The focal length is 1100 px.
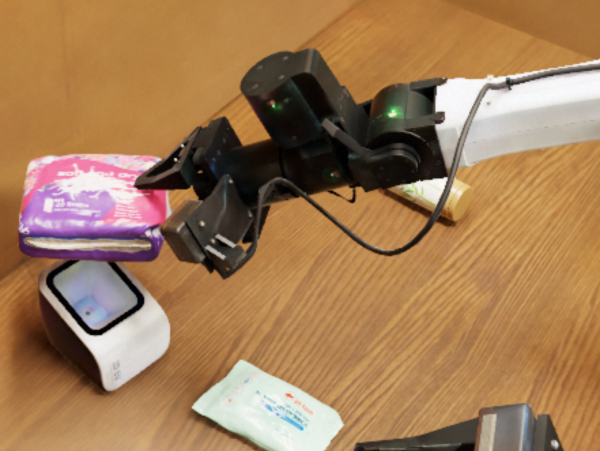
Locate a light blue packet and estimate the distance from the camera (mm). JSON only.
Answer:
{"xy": [238, 409], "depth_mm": 1071}

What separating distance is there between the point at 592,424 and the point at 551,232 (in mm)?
287

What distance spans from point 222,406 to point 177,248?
0.709 feet

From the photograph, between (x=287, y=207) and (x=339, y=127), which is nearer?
(x=339, y=127)

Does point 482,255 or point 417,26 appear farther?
point 417,26

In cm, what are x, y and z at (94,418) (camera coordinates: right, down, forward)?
(-20.0, 18.8, 107.8)

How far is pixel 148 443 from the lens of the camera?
106.2 cm

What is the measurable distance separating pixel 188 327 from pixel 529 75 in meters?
0.484

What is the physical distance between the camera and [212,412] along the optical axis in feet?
3.521

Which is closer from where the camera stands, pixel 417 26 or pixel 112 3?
pixel 112 3

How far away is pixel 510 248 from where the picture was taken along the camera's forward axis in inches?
51.40

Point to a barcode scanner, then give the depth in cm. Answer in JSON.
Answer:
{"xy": [114, 326], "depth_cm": 108.7}

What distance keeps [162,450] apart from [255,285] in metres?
0.240

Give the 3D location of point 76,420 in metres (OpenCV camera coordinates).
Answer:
(-0.217, 0.189, 1.075)

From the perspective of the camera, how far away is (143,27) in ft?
4.005

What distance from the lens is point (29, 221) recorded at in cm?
96.7

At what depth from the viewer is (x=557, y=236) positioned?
52.29 inches

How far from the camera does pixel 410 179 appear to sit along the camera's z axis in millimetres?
896

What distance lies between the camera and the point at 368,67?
156.1 cm
